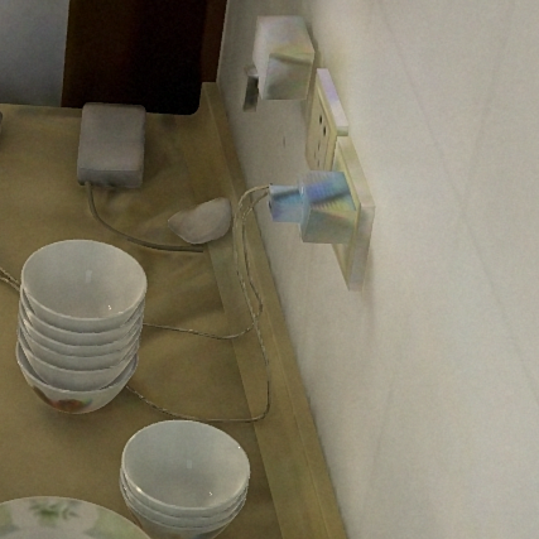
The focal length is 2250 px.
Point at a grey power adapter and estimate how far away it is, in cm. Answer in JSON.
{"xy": [124, 139], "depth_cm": 244.4}
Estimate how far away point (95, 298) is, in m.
2.122
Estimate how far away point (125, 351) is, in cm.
208.1
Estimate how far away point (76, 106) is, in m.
2.526
